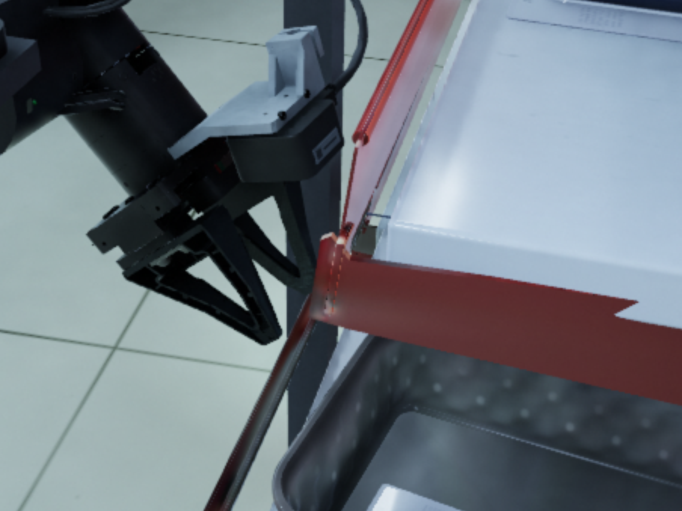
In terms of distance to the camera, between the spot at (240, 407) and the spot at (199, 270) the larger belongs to the spot at (199, 270).
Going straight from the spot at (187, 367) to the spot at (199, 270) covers 0.27 metres.
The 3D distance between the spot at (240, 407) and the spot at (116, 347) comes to 0.26 metres.
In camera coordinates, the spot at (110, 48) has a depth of 0.55 metres.
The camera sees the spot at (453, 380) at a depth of 0.74 metres.
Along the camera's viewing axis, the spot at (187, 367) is 1.90 metres out.
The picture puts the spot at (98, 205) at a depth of 2.29 metres.
